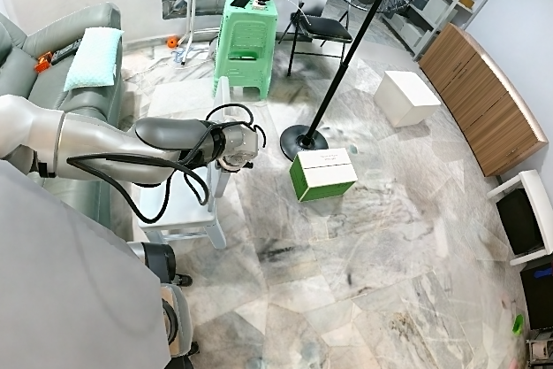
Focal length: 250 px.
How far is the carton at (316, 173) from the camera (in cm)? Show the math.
Real size: about 33.6 cm
Edge pixels: (290, 178), (353, 167)
Size in pixels = sqrt((353 - 290)^2 + (178 - 167)^2) = 64 px
Distance = focal length * real size / size in pixels = 250 * 33.6 / 64 = 131.2 cm
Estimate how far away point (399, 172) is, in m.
1.612
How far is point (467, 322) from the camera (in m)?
1.288
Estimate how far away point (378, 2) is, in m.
0.655
